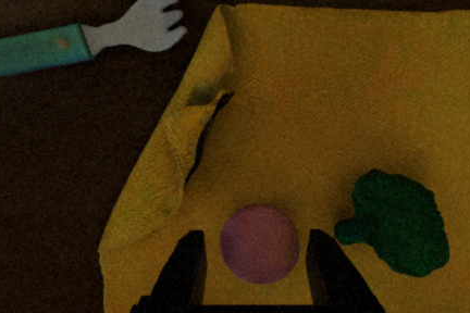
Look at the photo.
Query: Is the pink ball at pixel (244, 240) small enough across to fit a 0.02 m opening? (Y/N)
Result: N
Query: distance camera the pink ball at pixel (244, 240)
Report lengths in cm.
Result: It's roughly 12.7 cm from the lens.
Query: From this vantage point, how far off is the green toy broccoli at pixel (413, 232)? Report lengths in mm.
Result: 109 mm from the camera.
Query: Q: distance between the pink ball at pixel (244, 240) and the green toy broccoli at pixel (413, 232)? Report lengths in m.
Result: About 0.074 m.
